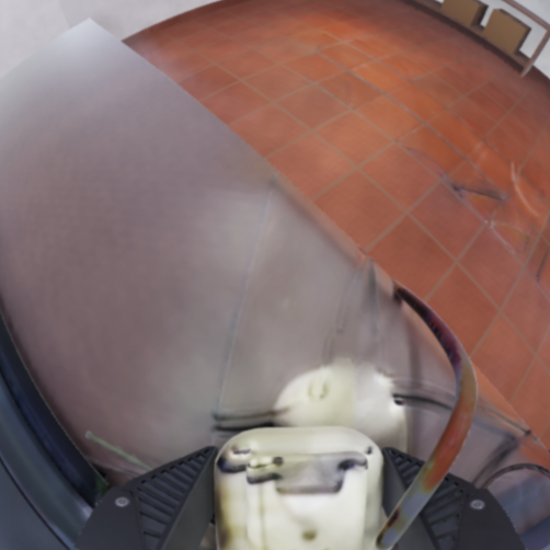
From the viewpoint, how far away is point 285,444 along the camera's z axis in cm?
10.2

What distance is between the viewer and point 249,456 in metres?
0.099

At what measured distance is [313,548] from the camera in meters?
0.081

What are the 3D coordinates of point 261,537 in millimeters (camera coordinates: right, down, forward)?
(-8, 103, 84)

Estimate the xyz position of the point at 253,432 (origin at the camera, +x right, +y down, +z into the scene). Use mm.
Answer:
(-10, 66, 112)

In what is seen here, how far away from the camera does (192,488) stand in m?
0.084

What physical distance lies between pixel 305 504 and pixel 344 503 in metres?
0.015

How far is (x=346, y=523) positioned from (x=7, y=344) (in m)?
0.200

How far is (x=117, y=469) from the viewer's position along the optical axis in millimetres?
122

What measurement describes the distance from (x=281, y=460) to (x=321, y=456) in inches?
0.60

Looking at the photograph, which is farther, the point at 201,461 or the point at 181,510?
the point at 201,461

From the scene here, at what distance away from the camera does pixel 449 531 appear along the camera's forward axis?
2.02 inches

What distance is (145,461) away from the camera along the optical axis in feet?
0.412

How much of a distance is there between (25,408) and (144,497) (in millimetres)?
94

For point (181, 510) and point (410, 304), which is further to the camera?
point (410, 304)

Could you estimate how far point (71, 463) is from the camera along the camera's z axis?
101mm

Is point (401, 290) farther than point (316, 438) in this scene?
Yes

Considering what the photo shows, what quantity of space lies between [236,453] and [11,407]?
0.122m

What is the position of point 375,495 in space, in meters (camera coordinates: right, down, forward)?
(0.038, 0.091, 0.092)

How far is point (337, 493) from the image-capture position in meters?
0.090
